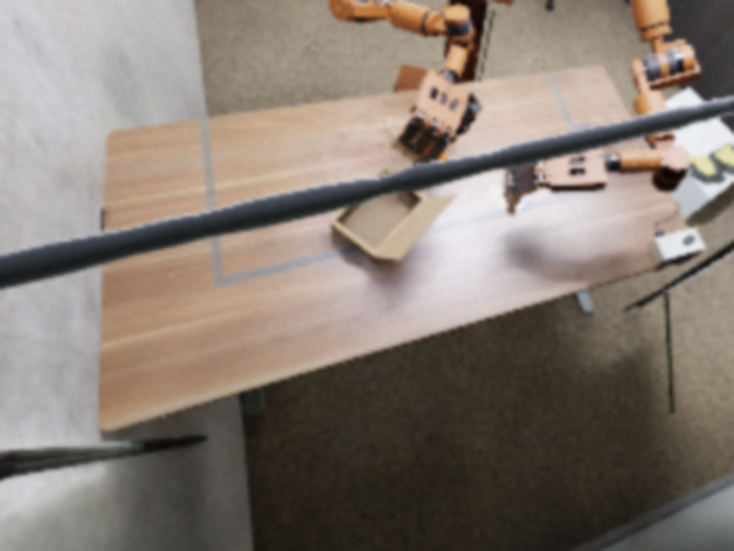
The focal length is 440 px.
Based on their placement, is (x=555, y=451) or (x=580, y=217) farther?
(x=555, y=451)

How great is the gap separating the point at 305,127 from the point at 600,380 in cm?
154.6

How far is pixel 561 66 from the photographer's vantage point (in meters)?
2.258

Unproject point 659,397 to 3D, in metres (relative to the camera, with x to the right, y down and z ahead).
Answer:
(1.289, 0.536, 1.700)

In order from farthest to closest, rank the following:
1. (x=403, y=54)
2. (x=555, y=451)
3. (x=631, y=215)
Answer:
(x=403, y=54) → (x=555, y=451) → (x=631, y=215)

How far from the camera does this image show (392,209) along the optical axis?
1170 mm

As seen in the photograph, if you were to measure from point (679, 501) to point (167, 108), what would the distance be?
248.5 centimetres

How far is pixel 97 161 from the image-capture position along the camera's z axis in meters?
1.309

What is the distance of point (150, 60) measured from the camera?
5.903 feet

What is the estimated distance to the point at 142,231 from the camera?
245 millimetres

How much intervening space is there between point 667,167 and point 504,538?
4.872 ft

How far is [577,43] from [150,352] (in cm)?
264.0

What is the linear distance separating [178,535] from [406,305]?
0.782 m

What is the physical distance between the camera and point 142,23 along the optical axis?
1.794 meters

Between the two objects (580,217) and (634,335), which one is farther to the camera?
(634,335)

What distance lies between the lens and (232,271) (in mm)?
1174

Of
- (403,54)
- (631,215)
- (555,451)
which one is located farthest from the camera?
(403,54)

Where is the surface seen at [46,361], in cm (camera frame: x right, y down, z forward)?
(-51.3, 12.5, 101.6)

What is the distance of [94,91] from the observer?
1364mm

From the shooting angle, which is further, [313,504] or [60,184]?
[313,504]

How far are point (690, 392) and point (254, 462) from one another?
69.97 inches

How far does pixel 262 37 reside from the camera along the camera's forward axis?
8.191 feet

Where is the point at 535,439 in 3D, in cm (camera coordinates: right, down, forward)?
(71.5, 64.7, 174.2)
